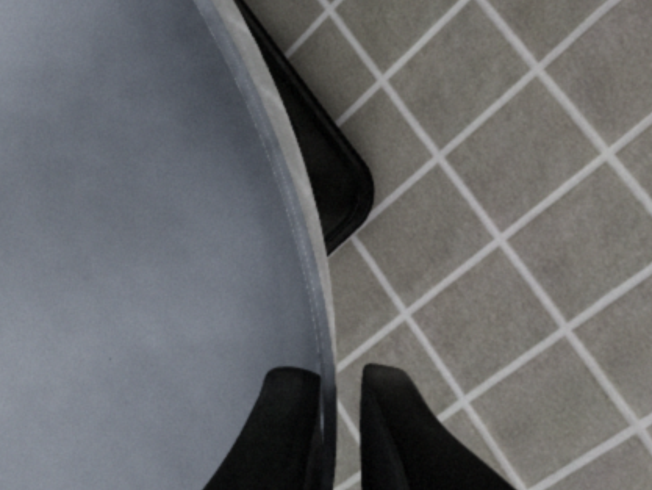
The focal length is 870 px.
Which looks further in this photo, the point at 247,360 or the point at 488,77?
the point at 488,77

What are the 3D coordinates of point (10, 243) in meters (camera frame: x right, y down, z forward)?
(-0.049, 0.000, 0.134)

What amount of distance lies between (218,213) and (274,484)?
47 mm

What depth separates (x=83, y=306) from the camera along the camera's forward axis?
13.3 centimetres

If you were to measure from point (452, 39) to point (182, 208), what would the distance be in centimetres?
22.7

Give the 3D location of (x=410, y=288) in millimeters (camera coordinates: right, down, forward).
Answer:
(32, 17, 336)

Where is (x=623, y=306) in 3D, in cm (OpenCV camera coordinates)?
(9.9, 2.0, 29.4)

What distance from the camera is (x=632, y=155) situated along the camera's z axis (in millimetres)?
291

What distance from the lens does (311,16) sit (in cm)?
35.6

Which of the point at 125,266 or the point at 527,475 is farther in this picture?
the point at 527,475

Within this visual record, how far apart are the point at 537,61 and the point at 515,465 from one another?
143mm

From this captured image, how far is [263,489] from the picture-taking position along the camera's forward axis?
0.079m

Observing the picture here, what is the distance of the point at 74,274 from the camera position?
0.431 ft

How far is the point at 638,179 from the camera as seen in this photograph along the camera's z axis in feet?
0.954

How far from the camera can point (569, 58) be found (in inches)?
11.84

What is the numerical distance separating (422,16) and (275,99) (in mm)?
247

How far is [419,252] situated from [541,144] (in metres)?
0.061

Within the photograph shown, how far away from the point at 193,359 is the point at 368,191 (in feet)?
0.712

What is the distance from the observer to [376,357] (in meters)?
0.345

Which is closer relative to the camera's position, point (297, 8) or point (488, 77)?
point (488, 77)

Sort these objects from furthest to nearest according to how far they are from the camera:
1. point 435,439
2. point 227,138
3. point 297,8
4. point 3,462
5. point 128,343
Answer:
point 297,8 > point 3,462 > point 128,343 > point 227,138 > point 435,439

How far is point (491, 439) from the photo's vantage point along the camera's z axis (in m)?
0.321

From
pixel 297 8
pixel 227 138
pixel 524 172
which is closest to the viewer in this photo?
pixel 227 138
